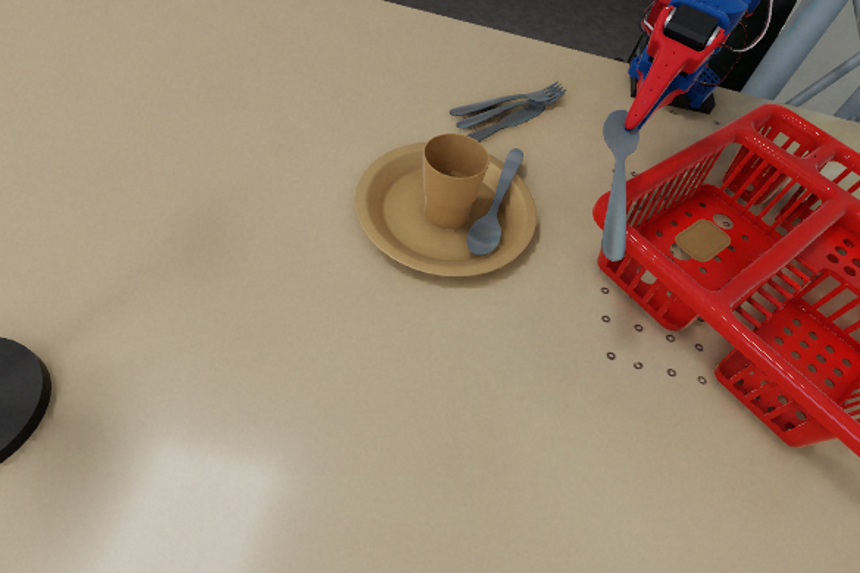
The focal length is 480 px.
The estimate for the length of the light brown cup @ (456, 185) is 8 centimetres.
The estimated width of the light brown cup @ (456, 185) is 5 centimetres.
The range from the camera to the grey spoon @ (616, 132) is 37 centimetres.
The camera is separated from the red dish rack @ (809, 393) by 31 centimetres.
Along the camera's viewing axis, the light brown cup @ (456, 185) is 38 centimetres out.
